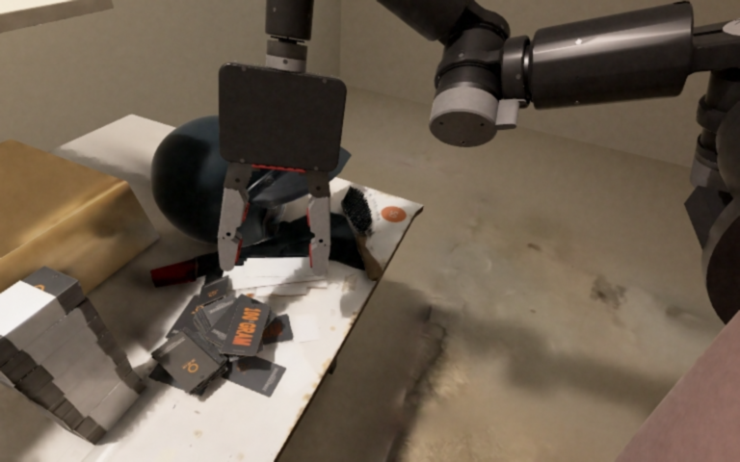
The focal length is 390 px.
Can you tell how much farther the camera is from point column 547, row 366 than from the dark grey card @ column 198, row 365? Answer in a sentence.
With the dark grey card @ column 198, row 365 set to zero depth, point column 547, row 366 sits at 93.3 centimeters.
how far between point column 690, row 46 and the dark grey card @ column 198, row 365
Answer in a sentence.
In the real scene, point column 690, row 46 and the dark grey card @ column 198, row 365 are separated by 65.5 centimeters, point to point.
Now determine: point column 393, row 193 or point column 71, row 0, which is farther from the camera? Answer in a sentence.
In terms of distance to the camera, between point column 393, row 193 and point column 71, row 0 the larger belongs to point column 393, row 193.
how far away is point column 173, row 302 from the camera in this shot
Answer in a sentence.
The distance from the camera to point column 173, row 302 is 68.2 centimeters.
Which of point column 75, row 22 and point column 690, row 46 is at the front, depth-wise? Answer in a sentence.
Looking at point column 75, row 22 and point column 690, row 46, what sits nearer the lens is point column 690, row 46.
